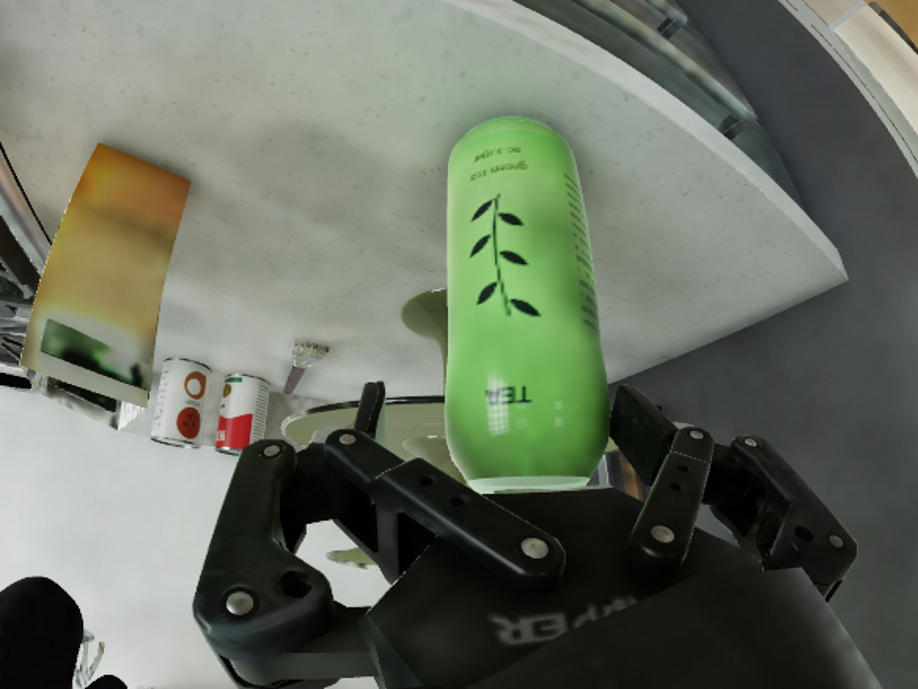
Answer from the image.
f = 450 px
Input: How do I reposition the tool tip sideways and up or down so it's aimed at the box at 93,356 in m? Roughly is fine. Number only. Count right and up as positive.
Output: [-0.19, +0.01]
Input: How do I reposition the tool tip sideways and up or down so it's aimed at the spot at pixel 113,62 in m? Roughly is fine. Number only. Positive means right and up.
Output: [-0.18, +0.16]
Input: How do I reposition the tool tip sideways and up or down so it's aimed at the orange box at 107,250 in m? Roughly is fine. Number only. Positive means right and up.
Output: [-0.19, +0.06]
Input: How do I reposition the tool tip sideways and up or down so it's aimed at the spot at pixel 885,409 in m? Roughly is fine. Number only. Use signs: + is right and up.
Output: [+0.36, -0.05]
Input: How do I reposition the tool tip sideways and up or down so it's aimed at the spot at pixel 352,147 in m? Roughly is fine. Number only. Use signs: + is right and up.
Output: [-0.06, +0.10]
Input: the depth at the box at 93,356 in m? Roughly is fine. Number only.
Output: 0.17
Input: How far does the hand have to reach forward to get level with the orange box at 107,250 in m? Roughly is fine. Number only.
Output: 0.05
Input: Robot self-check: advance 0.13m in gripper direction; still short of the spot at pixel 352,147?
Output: No
